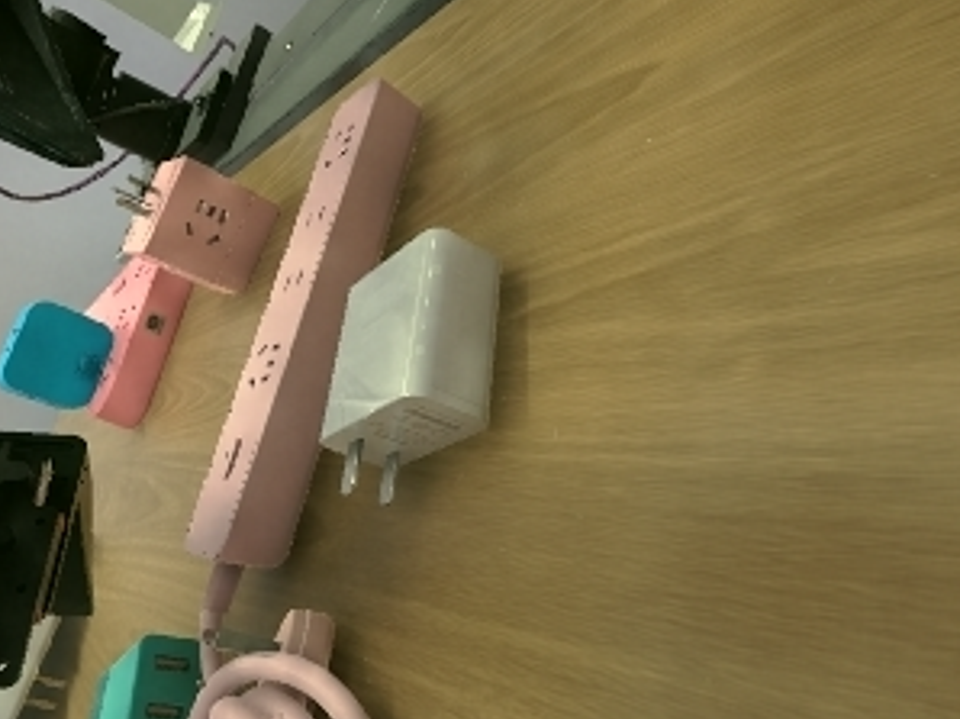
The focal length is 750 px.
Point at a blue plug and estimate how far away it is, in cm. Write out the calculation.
Pixel: (66, 349)
Edge pixels: (36, 402), (73, 310)
Apparent size = sqrt((73 - 36)^2 + (402 - 310)^2) = 99 px
Real size: about 6.6 cm
Depth = focal length * real size / apparent size = 750 * 6.6 / 99 = 50.0 cm
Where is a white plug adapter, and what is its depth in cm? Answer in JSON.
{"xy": [423, 401], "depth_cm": 19.6}
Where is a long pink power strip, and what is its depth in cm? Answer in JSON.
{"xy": [227, 517], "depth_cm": 26.3}
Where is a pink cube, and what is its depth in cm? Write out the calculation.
Pixel: (185, 211)
Edge pixels: (165, 270), (209, 168)
Apparent size = sqrt((209 - 165)^2 + (270 - 168)^2) = 111 px
Real size: about 6.3 cm
Depth = focal length * real size / apparent size = 750 * 6.3 / 111 = 42.6 cm
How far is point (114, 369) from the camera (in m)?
0.514
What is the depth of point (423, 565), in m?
0.210
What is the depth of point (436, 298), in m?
0.208
